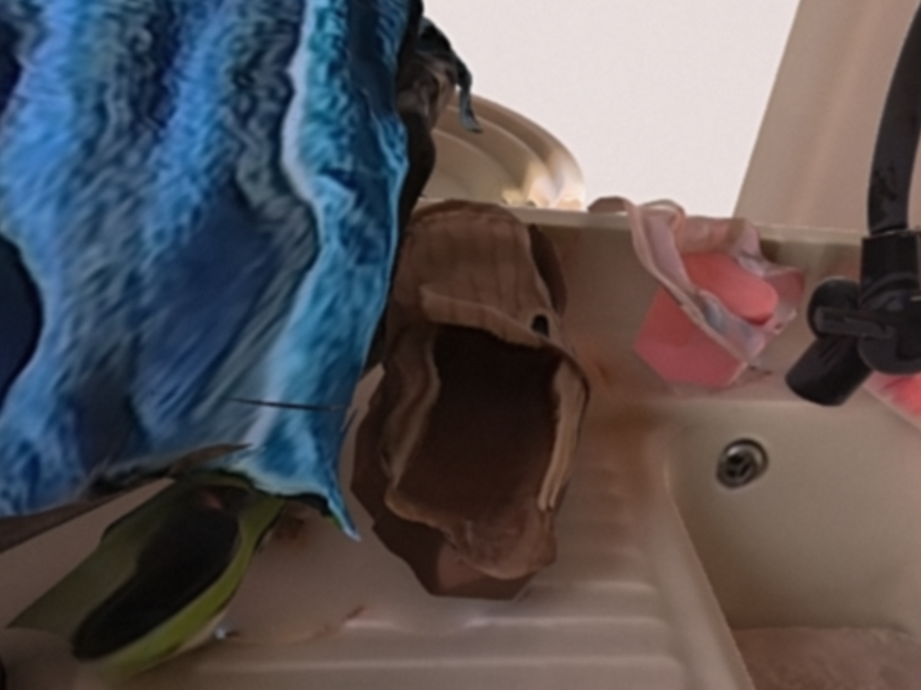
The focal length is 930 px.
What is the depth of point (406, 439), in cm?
37.4
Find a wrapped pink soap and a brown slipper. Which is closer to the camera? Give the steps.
Wrapped pink soap: pixel (683, 340), depth ≈ 53.9 cm
Brown slipper: pixel (467, 398), depth ≈ 40.7 cm
Compare the depths: 40.7 < 53.9
Answer: brown slipper
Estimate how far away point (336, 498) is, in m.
0.289
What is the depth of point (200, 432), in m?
0.273
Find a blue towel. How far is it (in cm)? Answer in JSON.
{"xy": [180, 234], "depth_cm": 23.4}
